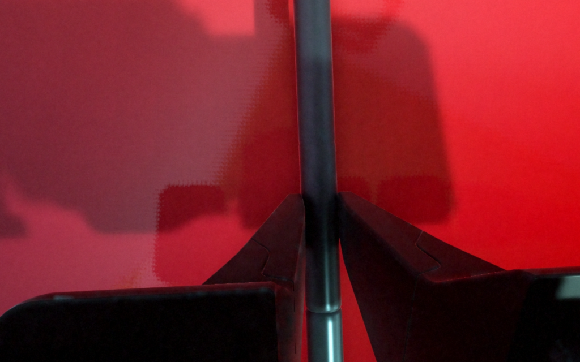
The dark grey metal rod located at (317, 255) sits 10.4 cm from the camera.
The distance between the camera and pixel (4, 323) comes out to 3.5 cm.
For pixel (174, 318) versus pixel (293, 355), the deeper object is pixel (293, 355).
Between pixel (373, 326) and pixel (297, 85), the greater distance from the camera belongs to pixel (297, 85).
The distance from the camera to pixel (379, 334) is 7.9 cm.
The real-world distance between the dark grey metal rod located at (317, 255) and pixel (297, 85) is approximately 5.0 cm.
The vector from pixel (293, 355) to pixel (373, 326) has a length of 2.8 cm.
